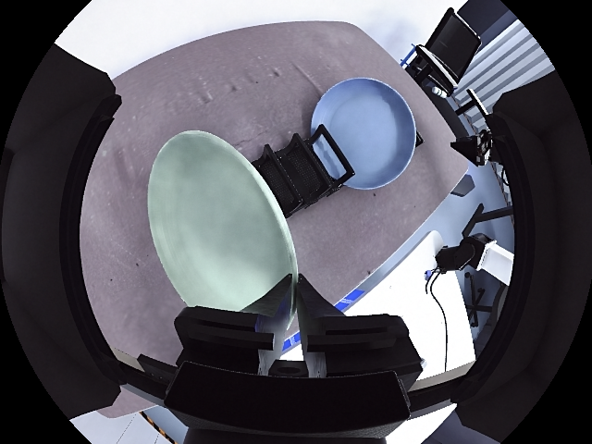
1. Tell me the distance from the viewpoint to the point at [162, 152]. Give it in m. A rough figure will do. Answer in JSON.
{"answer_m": 0.15}
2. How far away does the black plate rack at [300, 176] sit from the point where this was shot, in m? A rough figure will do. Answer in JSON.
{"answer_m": 0.36}
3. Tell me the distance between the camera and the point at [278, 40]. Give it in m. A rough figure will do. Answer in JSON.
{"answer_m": 0.45}
